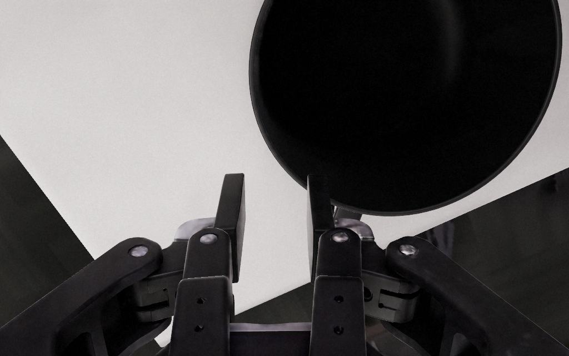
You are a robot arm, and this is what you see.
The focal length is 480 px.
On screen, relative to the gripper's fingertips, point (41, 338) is lower.
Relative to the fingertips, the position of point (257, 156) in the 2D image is higher.
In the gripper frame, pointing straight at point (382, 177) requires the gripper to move down.
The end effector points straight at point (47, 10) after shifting 12.4 cm left and 4.8 cm up.
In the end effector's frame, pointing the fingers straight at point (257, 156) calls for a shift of 1.3 cm left and 3.7 cm down.
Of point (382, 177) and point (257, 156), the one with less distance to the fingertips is point (382, 177).
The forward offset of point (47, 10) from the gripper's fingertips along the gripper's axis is 11.4 cm.
